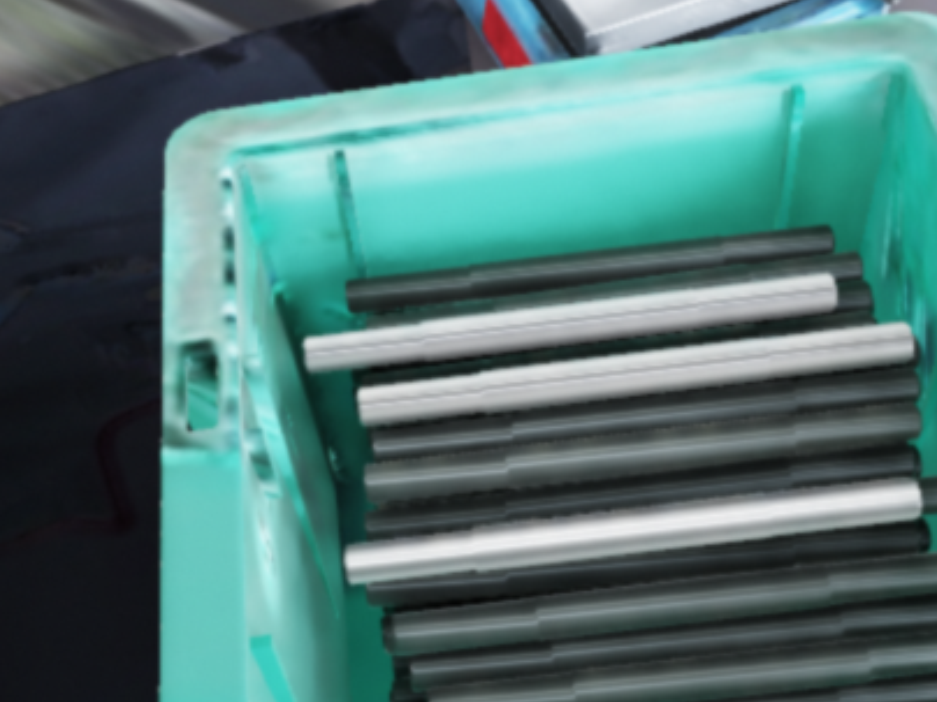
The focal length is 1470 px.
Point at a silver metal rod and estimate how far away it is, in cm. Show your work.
Pixel: (402, 408)
Edges: (357, 407), (913, 340)
Size in the image = sqrt((913 - 357)^2 + (407 - 340)^2) = 560 px
Real size: about 13.5 cm
Distance = focal length * real size / size in the image = 1470 * 13.5 / 560 = 35.4 cm
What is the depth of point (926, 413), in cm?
38.5
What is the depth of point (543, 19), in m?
0.58
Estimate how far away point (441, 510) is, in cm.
36.0
